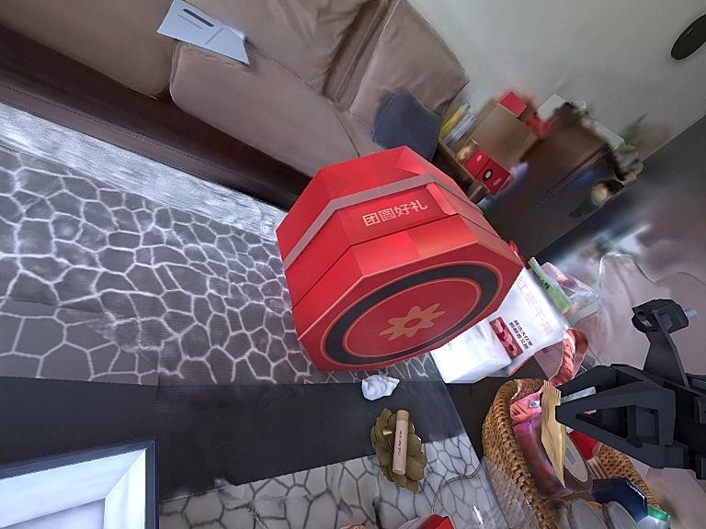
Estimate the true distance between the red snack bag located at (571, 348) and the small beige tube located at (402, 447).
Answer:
320 millimeters
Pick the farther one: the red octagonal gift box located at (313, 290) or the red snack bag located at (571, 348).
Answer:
The red snack bag
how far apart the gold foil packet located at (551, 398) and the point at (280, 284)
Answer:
354 millimeters
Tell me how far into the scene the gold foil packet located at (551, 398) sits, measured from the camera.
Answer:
297 millimeters
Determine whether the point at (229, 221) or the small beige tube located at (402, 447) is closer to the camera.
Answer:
The small beige tube located at (402, 447)
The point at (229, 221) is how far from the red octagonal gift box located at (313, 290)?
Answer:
243 millimeters
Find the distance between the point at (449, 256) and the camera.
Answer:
277 millimeters
